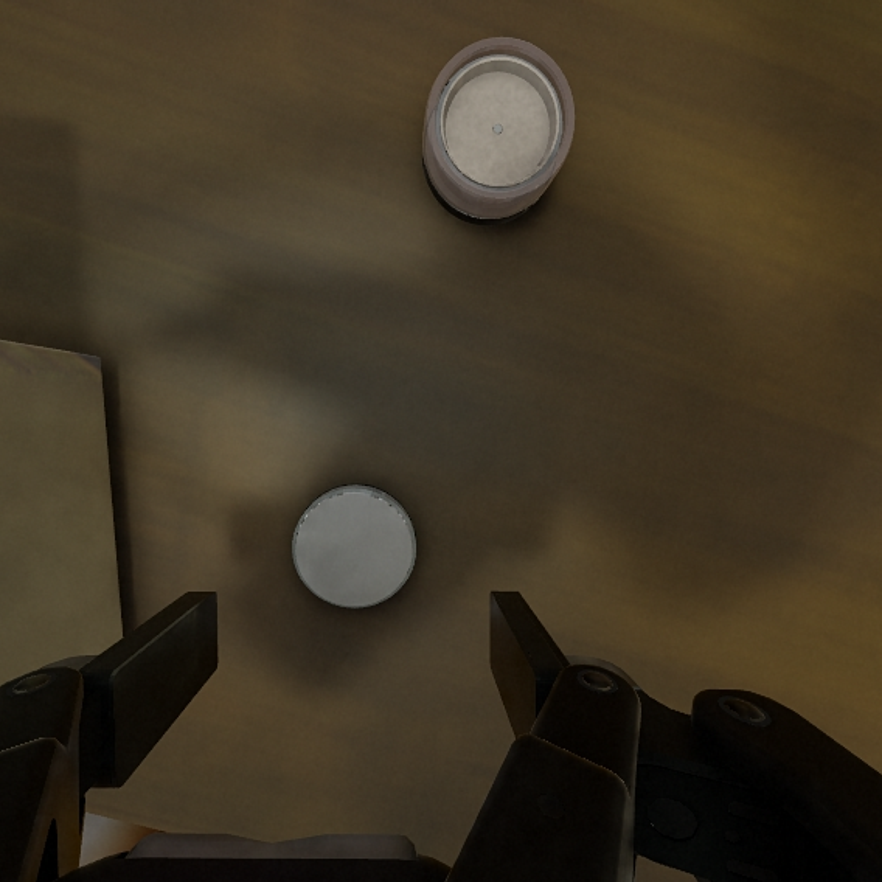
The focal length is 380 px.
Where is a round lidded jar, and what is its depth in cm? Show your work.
Position in the image: (503, 134)
Edge pixels: (424, 131), (574, 131)
Size in pixels = 574 − 424 = 150 px
True size ≈ 5.8 cm
Depth = focal length × true size ÷ size in pixels = 380 × 5.8 ÷ 150 = 14.7 cm
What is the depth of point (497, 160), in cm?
15.3
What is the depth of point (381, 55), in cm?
16.3
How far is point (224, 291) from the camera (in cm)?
17.2
